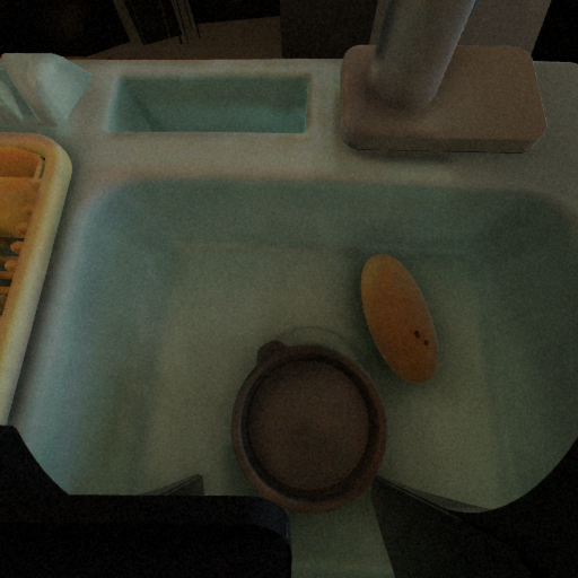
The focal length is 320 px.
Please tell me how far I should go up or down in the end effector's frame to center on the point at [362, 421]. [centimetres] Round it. 3 up
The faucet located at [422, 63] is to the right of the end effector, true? yes
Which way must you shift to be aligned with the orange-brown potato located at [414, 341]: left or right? right
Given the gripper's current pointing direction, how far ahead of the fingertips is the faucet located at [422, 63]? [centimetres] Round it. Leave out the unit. 3
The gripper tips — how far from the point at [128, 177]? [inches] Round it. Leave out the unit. 6
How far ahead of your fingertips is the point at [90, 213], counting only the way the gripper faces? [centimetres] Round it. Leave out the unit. 4
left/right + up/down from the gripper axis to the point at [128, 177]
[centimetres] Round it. 7 left, 13 up
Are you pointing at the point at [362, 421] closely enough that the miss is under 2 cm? no
